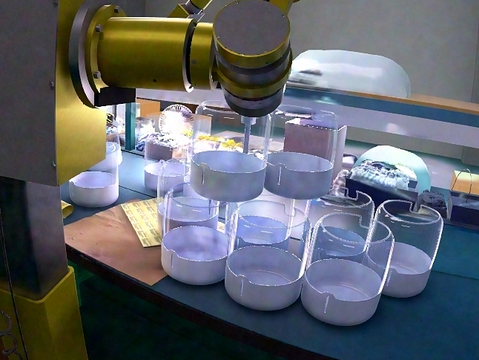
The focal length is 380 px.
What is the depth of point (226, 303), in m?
0.769
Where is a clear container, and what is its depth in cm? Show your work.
Position in the image: (253, 282)
Edge pixels: (227, 250), (306, 260)
Span in pixels = √((306 − 227)² + (260 − 250)²) = 80 px
True span ≈ 16.7 cm
Depth = focal length × true span ÷ span in pixels = 380 × 16.7 ÷ 80 = 79.3 cm
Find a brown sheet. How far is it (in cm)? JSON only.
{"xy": [113, 239], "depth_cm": 99.2}
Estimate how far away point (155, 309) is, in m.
1.762
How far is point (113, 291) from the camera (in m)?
1.869
